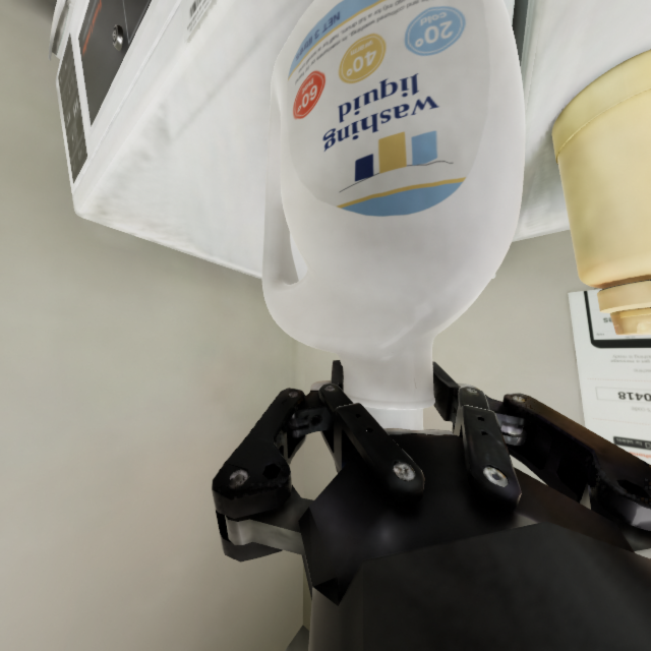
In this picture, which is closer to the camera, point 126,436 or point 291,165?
point 291,165

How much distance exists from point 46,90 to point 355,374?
92.0 cm

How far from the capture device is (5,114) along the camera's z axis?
0.456 metres

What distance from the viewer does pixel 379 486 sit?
0.224 ft

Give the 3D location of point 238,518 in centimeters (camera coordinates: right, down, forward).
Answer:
(-2.5, 5.6, 6.6)

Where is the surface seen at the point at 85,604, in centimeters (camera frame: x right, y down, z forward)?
(-52.2, 60.9, 49.4)

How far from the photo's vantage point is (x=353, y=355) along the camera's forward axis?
0.132 metres

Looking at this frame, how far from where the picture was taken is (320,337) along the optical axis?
136mm

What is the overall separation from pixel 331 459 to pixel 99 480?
0.751 metres

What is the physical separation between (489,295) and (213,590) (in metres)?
1.258

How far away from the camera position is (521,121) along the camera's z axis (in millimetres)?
108

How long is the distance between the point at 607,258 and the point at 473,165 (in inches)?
9.21

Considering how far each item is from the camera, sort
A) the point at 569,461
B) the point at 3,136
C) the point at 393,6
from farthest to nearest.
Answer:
the point at 3,136 > the point at 393,6 > the point at 569,461

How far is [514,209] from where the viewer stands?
0.349 feet

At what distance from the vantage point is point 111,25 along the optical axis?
0.275m

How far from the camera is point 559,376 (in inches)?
23.49

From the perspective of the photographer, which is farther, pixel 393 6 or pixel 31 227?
pixel 31 227

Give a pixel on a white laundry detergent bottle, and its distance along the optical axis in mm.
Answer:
(410, 132), 114 mm
